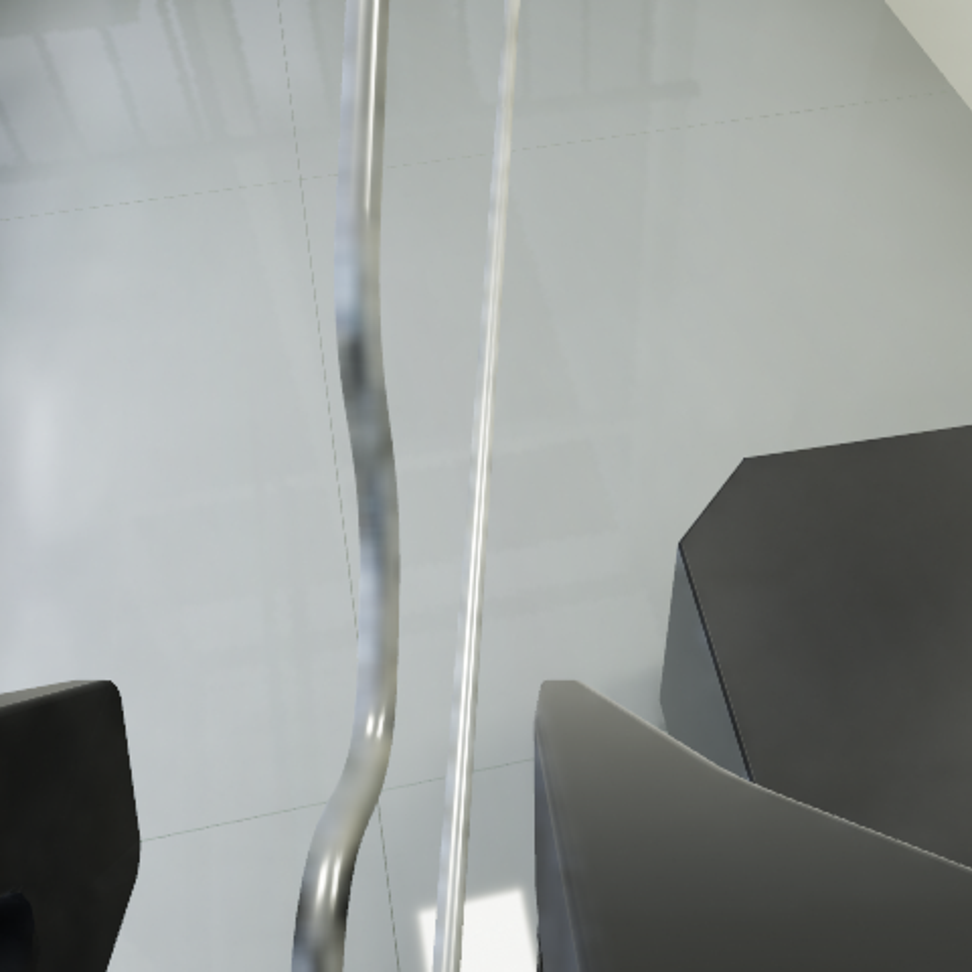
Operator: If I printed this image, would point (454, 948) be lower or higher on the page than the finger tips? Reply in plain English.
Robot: In the image, point (454, 948) appears lower than the finger tips.
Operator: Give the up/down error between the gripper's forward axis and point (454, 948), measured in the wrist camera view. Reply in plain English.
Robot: 0.032 metres down in the wrist view.
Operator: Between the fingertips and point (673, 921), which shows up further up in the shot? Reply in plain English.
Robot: The fingertips are further up in the shot.
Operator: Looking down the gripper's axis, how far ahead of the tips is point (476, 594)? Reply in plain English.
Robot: 0.052 metres from the fingertips.
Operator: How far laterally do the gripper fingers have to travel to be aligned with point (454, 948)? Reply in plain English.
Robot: Probably 0.005 metres right.
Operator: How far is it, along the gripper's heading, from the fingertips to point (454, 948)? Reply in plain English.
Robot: That'd be 0.021 metres.
